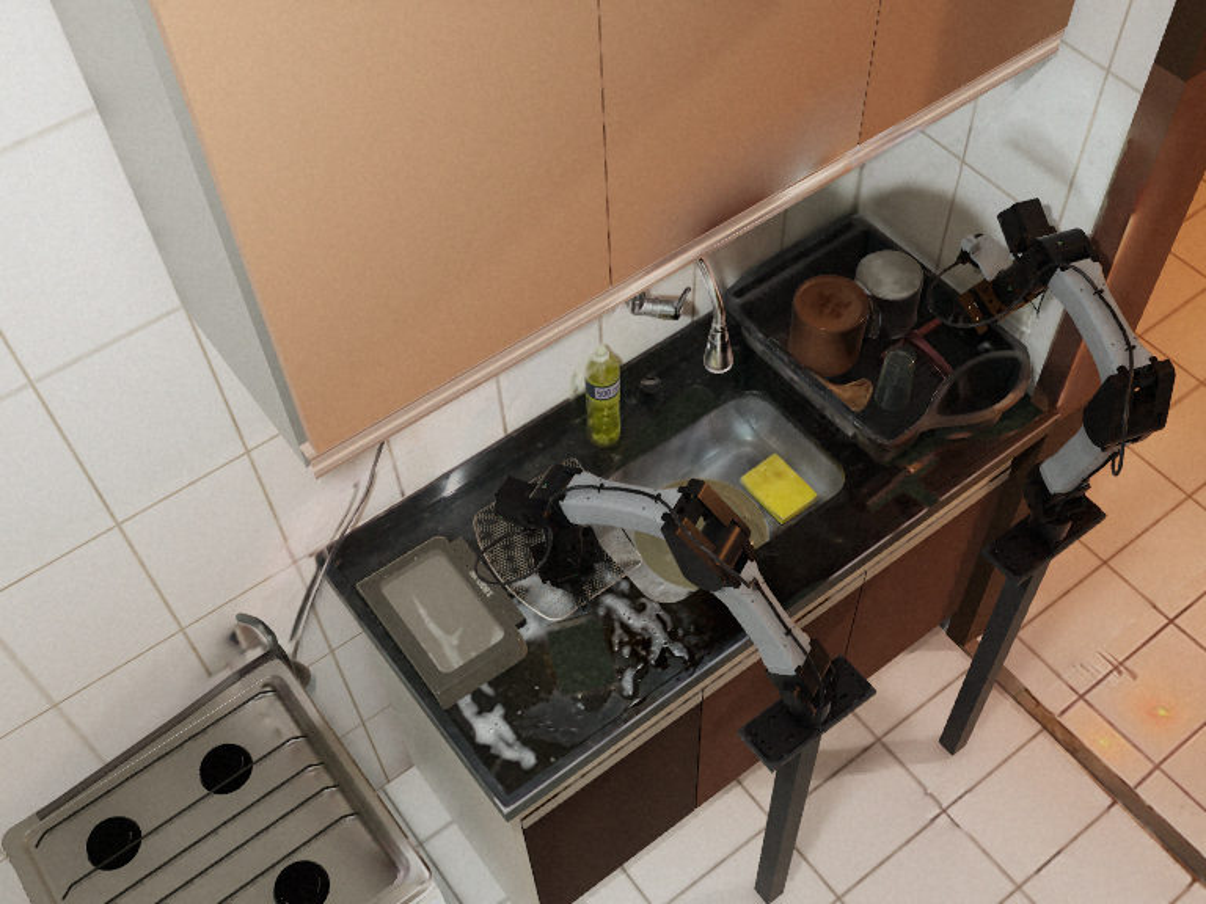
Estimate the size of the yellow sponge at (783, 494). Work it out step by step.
Physical size ~ 12.2 cm
Edge pixels: (755, 466), (802, 513)
Apparent size = sqrt((802 - 755)**2 + (513 - 466)**2) = 66 px
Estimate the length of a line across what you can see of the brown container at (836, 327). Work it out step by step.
Physical size ~ 12.7 cm
Edge pixels: (791, 316), (863, 334)
Apparent size = sqrt((863 - 791)**2 + (334 - 316)**2) = 74 px
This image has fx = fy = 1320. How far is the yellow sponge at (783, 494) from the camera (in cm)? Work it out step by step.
Distance from the camera = focal length * physical size / apparent size = 1320 * 12.2 / 66 = 244.0 cm
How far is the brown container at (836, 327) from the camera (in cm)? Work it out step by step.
Distance from the camera = focal length * physical size / apparent size = 1320 * 12.7 / 74 = 226.5 cm
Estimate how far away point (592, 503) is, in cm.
179.9
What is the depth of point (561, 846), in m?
2.307
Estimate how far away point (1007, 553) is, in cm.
212.9
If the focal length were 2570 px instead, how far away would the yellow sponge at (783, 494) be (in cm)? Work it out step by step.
Distance from the camera = focal length * physical size / apparent size = 2570 * 12.2 / 66 = 475.1 cm
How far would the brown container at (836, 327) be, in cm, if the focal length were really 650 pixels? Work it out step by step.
Distance from the camera = focal length * physical size / apparent size = 650 * 12.7 / 74 = 111.6 cm
